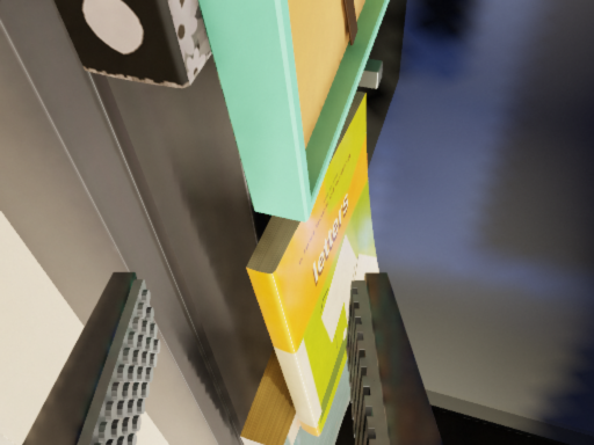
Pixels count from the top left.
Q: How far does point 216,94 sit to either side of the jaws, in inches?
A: left 0.7 in
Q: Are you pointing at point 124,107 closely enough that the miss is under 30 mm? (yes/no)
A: no
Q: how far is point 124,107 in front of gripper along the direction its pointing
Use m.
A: 0.110 m
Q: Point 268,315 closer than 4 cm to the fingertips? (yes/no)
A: no
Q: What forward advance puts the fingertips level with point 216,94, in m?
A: 0.094 m
